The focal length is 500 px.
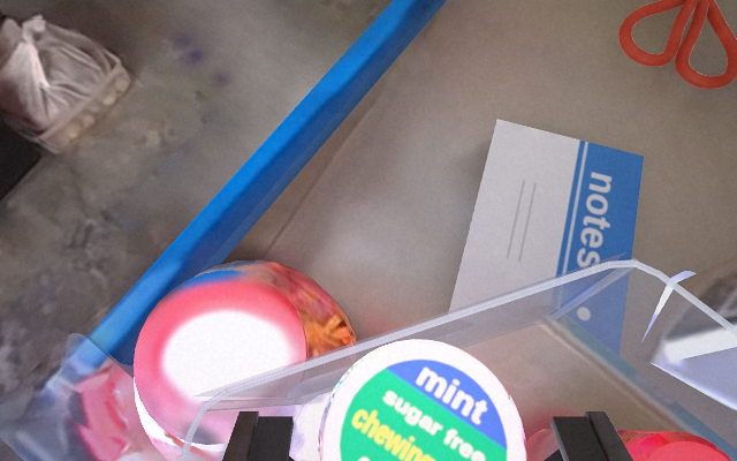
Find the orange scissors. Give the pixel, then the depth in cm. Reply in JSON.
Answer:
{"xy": [624, 30], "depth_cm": 49.4}

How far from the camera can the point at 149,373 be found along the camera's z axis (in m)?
0.264

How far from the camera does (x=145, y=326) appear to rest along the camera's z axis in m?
0.274

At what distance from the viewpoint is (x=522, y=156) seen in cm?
45.0

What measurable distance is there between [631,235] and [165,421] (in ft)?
1.239

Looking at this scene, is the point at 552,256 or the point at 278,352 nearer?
the point at 278,352

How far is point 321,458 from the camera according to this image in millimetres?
121

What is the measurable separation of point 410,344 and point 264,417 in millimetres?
41

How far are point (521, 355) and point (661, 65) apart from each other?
1.352 ft

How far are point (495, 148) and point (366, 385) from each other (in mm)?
364

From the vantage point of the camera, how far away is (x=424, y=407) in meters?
0.125

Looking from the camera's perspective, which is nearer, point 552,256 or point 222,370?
point 222,370

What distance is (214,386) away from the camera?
0.262 m

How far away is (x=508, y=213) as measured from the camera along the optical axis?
1.412ft

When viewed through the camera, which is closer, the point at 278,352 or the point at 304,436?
the point at 304,436

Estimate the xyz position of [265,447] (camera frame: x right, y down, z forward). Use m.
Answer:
(-0.021, 0.045, 0.103)

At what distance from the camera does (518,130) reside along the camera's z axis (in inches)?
18.10

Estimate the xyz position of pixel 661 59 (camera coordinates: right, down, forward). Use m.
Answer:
(0.281, -0.164, 0.482)
